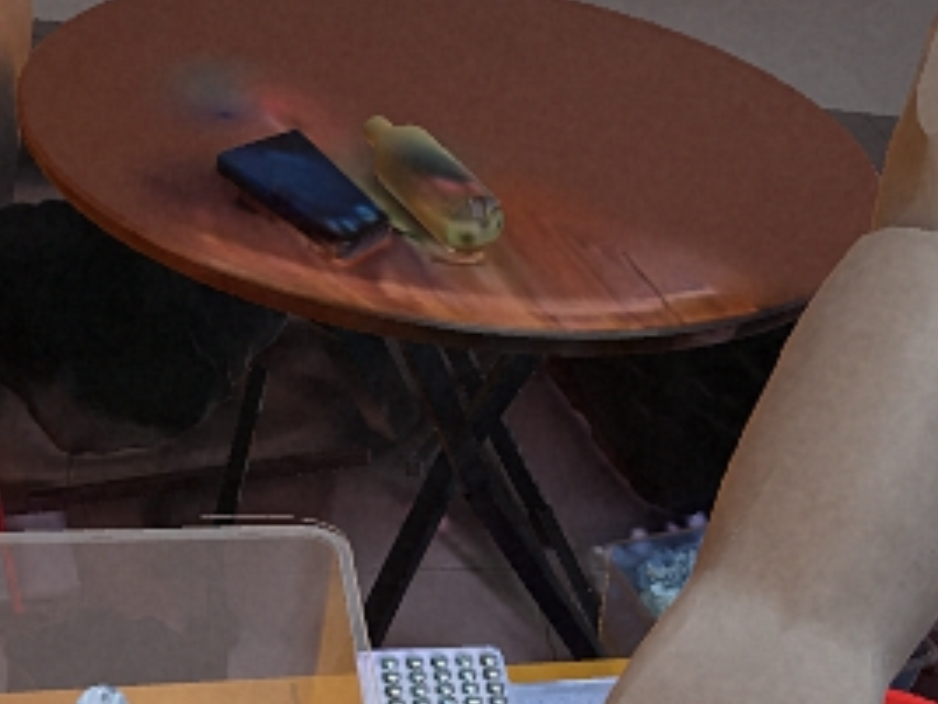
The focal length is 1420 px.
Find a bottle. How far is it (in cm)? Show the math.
Position in the image: (453, 190)
Endpoints: (406, 206), (454, 157)
Span in the image = √((454 − 406)² + (206 − 157)²) = 69 px
Physical span ≈ 4.9 cm
Distance from the camera = focal length × physical span ÷ span in the image = 1420 × 4.9 ÷ 69 = 100.8 cm
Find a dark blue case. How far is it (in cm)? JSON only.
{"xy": [285, 187], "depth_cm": 101.2}
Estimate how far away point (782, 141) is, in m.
1.28
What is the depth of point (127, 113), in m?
1.11
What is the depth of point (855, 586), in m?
0.51
